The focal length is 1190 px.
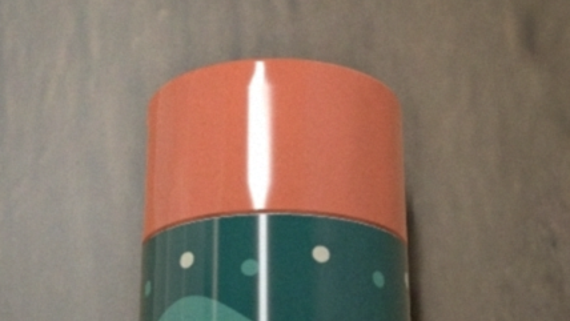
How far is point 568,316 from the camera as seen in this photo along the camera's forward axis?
13.2 centimetres

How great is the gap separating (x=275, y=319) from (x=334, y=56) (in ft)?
0.156

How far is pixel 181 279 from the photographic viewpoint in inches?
4.28

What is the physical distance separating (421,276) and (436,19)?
1.28 inches

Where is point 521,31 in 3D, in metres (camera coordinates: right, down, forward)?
(0.029, -0.016, 0.145)

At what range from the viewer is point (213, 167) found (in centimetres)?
11.1

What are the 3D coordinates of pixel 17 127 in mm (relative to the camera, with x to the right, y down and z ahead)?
(-32, -4, 139)

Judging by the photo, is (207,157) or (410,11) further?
(410,11)

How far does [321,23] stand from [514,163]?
2.9 centimetres

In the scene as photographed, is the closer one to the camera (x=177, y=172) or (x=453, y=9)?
(x=177, y=172)

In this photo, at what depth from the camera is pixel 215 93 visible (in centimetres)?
11.3

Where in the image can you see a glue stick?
(261,179)

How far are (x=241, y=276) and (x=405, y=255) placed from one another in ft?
0.062

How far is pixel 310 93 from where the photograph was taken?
0.113m

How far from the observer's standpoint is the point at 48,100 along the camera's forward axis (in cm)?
14.1

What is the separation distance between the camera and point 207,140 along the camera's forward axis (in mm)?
112

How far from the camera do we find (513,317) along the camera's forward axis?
13.2 centimetres
